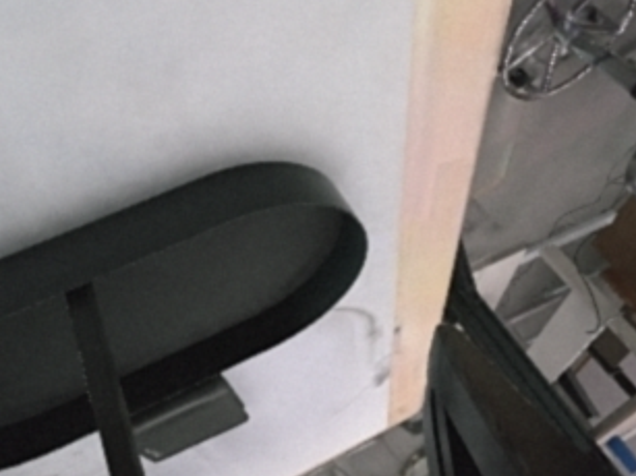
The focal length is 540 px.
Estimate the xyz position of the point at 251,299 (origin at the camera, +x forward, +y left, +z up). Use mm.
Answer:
(364, 46, -42)

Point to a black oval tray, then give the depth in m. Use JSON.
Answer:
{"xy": [67, 363], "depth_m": 0.321}

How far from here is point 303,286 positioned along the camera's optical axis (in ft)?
1.25

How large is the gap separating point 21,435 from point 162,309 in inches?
5.04

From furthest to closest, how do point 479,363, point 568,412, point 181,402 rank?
point 568,412 → point 181,402 → point 479,363

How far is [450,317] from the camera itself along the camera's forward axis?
1620 millimetres

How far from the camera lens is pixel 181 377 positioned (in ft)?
1.18

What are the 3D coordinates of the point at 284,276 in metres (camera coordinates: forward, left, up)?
(0.362, 0.023, -0.026)

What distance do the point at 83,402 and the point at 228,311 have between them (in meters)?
0.11

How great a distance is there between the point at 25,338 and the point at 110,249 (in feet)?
0.31

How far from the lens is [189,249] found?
0.960 feet

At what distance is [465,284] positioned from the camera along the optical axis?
160.4 centimetres

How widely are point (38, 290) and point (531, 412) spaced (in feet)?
0.69

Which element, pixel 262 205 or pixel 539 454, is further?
pixel 262 205

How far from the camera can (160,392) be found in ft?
1.17

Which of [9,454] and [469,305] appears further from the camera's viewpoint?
[469,305]

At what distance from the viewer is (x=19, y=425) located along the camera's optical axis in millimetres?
344

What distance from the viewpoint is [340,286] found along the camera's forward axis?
14.18 inches
